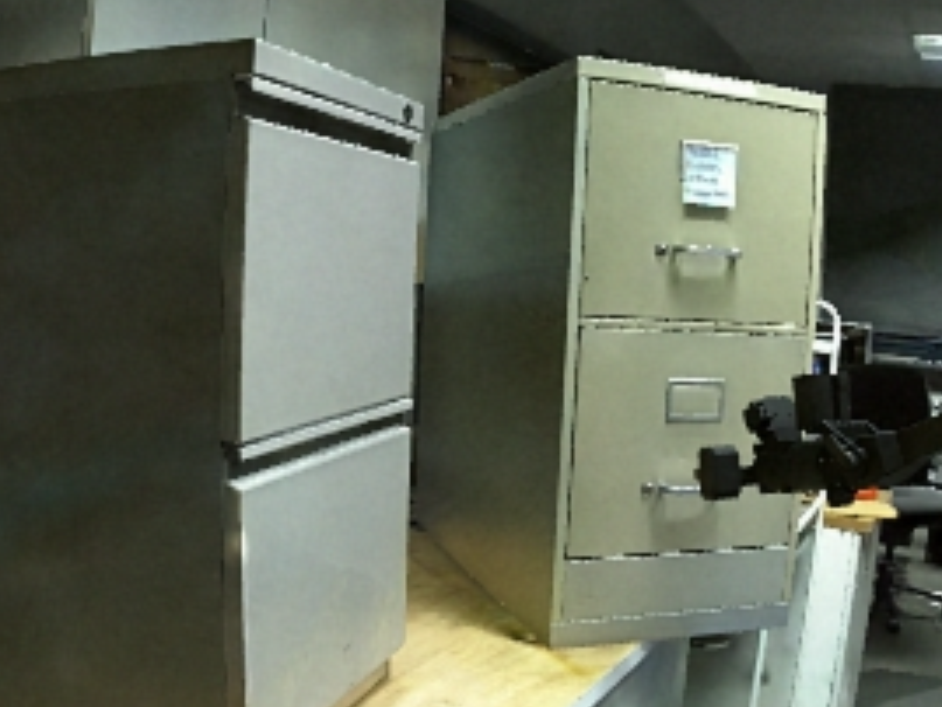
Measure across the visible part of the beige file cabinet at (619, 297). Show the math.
Actual size ≈ 76.8 cm
Edge pixels: (605, 643), (630, 63)
Size in the image = √((630 − 605)² + (643 − 63)²) = 581 px
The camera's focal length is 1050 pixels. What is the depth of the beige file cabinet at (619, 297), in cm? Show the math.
Distance from the camera = focal length × actual size ÷ size in the image = 1050 × 76.8 ÷ 581 = 138.8 cm
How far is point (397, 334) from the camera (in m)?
1.141
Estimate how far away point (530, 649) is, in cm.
137.8
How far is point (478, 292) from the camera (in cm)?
164.5
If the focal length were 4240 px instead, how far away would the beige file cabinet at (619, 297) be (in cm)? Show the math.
Distance from the camera = focal length × actual size ÷ size in the image = 4240 × 76.8 ÷ 581 = 560.5 cm
